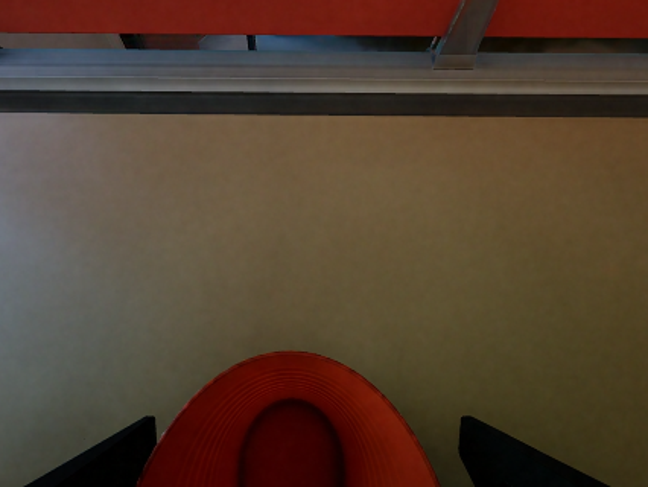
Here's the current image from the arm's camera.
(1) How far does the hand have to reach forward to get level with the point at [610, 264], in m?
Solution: 0.120 m.
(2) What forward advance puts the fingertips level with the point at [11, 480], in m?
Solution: 0.035 m.
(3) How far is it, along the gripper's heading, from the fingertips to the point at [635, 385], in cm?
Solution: 6.3 cm.
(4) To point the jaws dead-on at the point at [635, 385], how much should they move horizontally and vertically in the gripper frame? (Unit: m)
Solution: 0.206 m right, 0.032 m down.
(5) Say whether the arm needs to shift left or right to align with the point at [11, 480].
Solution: Left.
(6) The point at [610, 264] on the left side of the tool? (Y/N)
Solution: N.
